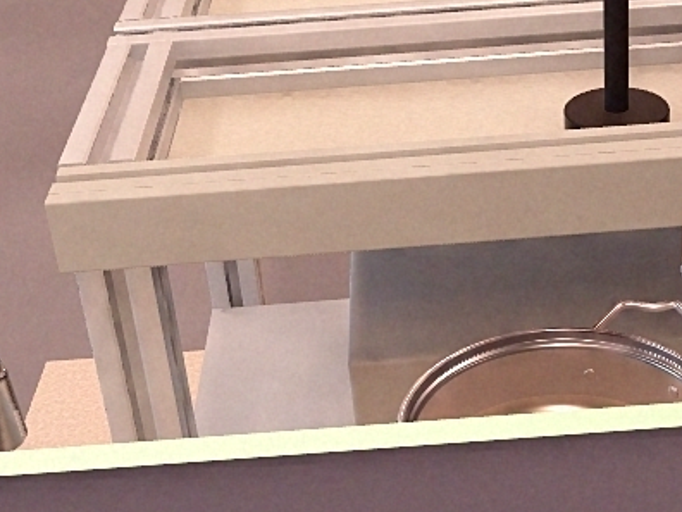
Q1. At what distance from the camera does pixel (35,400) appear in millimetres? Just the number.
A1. 1461

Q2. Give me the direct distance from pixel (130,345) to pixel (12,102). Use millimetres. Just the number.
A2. 1379

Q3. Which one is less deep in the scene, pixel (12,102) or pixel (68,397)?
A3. pixel (68,397)

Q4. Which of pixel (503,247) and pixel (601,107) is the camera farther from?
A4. pixel (503,247)

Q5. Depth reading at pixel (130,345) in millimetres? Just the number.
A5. 804

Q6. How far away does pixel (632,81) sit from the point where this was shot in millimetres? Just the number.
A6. 866

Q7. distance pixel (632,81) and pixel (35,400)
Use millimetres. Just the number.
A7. 801

